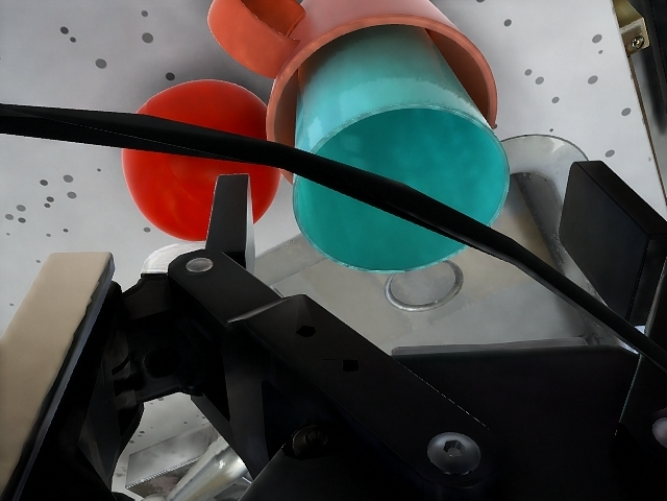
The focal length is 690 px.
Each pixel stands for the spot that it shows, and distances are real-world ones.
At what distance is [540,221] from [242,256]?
0.858 ft

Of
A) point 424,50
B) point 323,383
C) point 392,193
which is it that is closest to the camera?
point 392,193

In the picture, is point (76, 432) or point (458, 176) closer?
point (76, 432)

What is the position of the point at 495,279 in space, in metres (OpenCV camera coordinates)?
(0.091, 0.016, 0.383)

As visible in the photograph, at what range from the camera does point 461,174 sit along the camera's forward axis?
0.17 m

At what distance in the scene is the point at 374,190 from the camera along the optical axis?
2.36 inches

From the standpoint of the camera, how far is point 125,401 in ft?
0.38

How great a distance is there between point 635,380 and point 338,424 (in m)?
0.04

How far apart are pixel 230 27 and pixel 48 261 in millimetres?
77

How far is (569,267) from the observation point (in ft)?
1.11

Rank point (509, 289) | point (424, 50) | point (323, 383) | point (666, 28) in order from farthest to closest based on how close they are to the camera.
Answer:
1. point (666, 28)
2. point (509, 289)
3. point (424, 50)
4. point (323, 383)

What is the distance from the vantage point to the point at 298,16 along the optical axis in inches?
6.95

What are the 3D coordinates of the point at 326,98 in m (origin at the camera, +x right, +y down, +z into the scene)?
(-0.001, -0.033, 0.150)

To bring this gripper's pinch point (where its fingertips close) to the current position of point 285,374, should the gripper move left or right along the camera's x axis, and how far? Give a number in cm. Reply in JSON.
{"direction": "left", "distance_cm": 2.3}

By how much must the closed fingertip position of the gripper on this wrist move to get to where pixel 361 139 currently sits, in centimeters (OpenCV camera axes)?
(-0.9, -1.6, 3.2)

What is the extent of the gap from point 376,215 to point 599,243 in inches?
2.27

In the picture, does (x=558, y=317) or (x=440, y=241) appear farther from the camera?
(x=558, y=317)

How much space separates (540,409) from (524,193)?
0.27 m

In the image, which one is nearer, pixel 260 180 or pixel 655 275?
pixel 655 275

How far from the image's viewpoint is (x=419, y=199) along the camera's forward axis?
61mm

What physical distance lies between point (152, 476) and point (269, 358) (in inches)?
10.62

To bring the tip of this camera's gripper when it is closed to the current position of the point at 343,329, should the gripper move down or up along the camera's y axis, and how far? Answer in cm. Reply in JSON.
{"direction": "down", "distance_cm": 2.7}

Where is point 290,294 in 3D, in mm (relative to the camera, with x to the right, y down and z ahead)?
(-24, 24, 374)

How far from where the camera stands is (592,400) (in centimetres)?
8.7

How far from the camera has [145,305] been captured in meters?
0.11

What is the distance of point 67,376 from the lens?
8.8 cm

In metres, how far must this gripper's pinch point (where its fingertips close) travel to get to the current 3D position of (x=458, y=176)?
0.02
